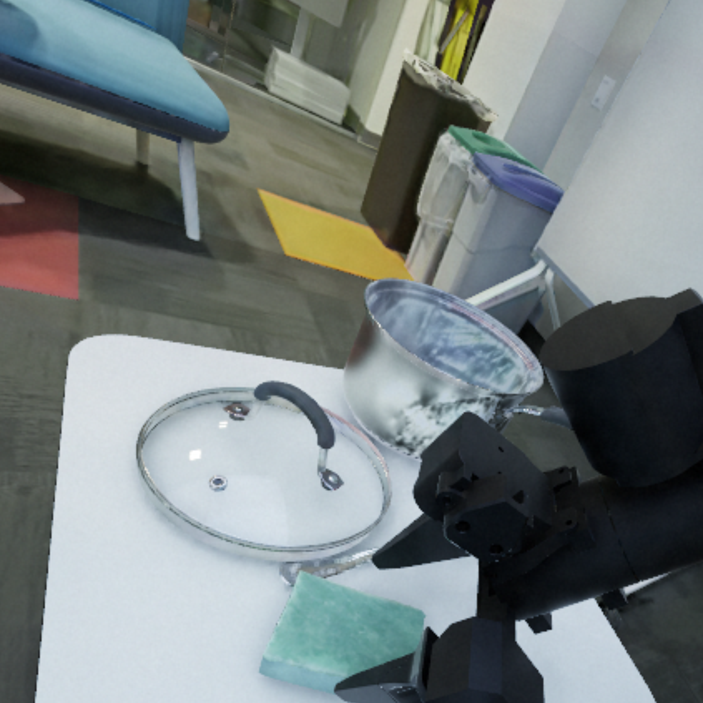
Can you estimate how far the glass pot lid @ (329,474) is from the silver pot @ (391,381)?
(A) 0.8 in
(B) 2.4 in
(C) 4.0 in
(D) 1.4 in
(C) 4.0 in
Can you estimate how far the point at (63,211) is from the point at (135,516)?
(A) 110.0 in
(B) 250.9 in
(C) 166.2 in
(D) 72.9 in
(D) 72.9 in
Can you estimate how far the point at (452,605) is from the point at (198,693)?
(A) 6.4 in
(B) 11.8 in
(A) 6.4 in
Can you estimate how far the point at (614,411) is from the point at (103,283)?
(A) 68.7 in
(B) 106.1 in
(A) 68.7 in
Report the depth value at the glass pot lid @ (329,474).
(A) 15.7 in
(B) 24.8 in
(A) 15.7 in
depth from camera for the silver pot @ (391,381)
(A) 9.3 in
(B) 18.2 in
(B) 18.2 in
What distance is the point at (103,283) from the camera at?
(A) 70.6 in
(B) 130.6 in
(A) 70.6 in
